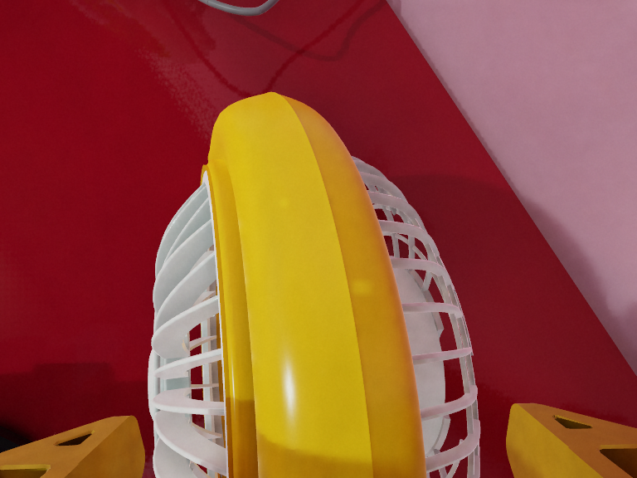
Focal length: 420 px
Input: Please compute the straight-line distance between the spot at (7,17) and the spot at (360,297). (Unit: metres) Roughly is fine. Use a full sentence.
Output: The real-world distance between the spot at (7,17) and the spot at (360,297) is approximately 0.40 m.
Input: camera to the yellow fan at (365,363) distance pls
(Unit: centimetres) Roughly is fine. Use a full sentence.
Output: The yellow fan at (365,363) is at a depth of 8 cm.
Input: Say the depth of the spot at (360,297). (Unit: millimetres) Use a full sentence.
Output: The depth of the spot at (360,297) is 87 mm.
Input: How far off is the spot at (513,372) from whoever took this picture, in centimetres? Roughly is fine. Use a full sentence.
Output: Along the camera's viewing axis, the spot at (513,372) is 37 cm out.
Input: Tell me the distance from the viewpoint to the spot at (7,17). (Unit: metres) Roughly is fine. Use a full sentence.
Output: The distance from the camera to the spot at (7,17) is 0.33 m.
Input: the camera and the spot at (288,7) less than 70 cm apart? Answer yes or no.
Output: yes
